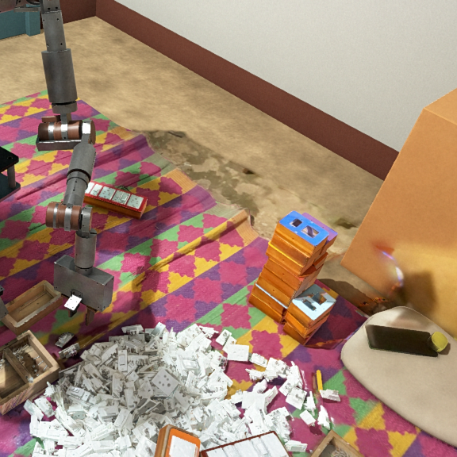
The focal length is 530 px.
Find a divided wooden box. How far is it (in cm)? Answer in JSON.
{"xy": [12, 387], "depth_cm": 127.7}
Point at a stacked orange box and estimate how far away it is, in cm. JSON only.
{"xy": [302, 260], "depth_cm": 137.9}
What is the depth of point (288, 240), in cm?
138.9
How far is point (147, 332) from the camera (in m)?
1.44
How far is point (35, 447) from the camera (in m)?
1.17
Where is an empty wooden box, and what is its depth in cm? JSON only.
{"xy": [44, 300], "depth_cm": 149.0}
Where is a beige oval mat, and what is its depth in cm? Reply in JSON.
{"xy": [397, 374], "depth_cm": 142.0}
